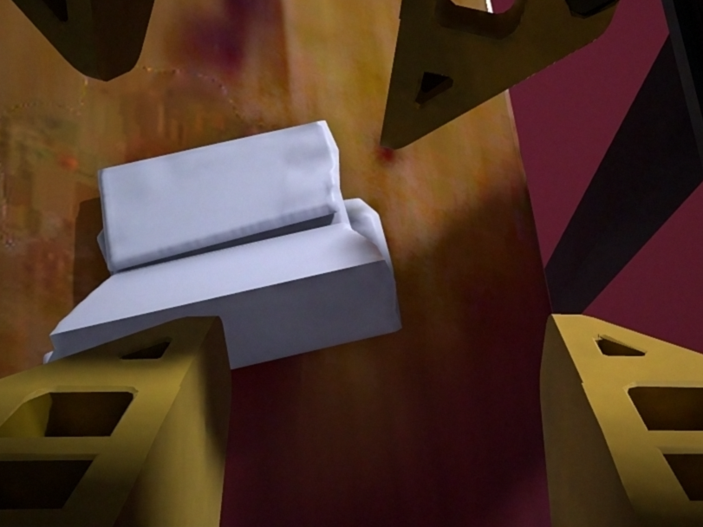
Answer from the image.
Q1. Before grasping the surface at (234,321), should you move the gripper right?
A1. No.

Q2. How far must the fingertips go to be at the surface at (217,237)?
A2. 22.2cm.

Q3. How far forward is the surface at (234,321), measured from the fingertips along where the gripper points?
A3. 13.2cm.

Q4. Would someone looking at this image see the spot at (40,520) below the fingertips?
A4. Yes.

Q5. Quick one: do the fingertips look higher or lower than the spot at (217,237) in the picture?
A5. Lower.

